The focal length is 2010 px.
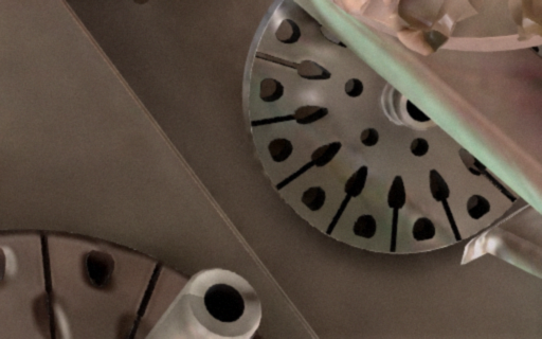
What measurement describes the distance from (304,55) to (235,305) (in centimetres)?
26.1

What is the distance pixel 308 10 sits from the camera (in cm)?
56.3

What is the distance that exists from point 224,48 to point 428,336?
126mm

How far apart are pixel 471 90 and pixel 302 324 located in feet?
0.255

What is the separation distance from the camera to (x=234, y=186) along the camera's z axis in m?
0.670

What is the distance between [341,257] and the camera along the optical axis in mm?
659

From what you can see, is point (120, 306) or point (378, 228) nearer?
point (120, 306)

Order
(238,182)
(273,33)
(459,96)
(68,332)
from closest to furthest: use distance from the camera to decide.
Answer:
(68,332) < (459,96) < (273,33) < (238,182)

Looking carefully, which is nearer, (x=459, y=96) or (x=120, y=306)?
(x=120, y=306)

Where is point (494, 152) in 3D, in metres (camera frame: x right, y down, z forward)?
(0.060, -0.005, 0.535)

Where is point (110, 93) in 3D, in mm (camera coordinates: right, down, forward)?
(-44, -21, 545)

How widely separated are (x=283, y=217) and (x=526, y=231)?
106 mm

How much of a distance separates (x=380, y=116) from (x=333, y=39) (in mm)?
68

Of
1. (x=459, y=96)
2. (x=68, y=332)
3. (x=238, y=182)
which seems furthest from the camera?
(x=238, y=182)

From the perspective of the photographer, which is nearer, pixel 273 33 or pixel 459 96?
pixel 459 96

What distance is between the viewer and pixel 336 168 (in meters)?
0.638

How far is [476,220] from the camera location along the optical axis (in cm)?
64.6

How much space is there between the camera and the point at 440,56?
537mm

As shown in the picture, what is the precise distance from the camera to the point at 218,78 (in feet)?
2.263

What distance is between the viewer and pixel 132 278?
48.9 centimetres

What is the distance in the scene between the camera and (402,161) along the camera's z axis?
2.102 feet

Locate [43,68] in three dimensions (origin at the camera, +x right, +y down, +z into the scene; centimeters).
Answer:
(-6.2, -2.8, 54.9)

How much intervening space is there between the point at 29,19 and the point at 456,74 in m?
0.119
